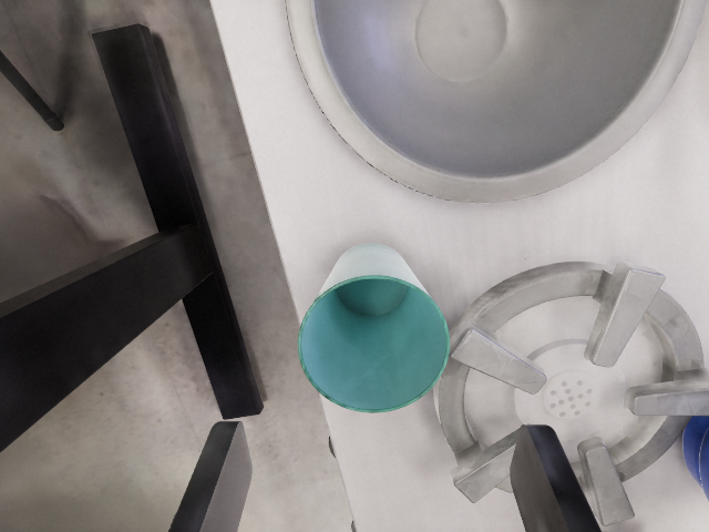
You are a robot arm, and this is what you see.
Input: Compare the depth of point <314, 149> and point <54, 377>. Which is farther? Use a full sentence.
Output: Of point <314, 149> and point <54, 377>, the one sitting further away is point <54, 377>.
Input: For the log: distance between the teal cup seen at <403, 348> and point <314, 149>? Reply in plain English.
Output: Straight-line distance, the teal cup seen at <403, 348> to point <314, 149>: 3.7 in.
Input: What's the z-distance of the teal cup seen at <403, 348> from the camera? Use a full sentence.
Output: The teal cup seen at <403, 348> sits 6.4 in from the camera.
Input: Estimate depth: point <155, 216>. Use a full sentence.
Output: The distance between the lens and point <155, 216> is 24.1 in.
